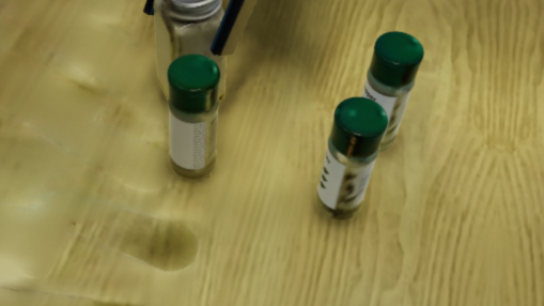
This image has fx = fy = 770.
Seen from the camera, the green capped spice bottle at 186,143 lies at a depth of 54.5cm.
The point at 360,189 appears at a camera distance of 54.1cm.
The point at 360,189 lies at a distance from the green capped spice bottle at 186,143 of about 12.6cm.
The distance from the camera to the point at 202,27 is 53.5cm.
The point at 342,122 appears at a camera distance of 49.5cm.
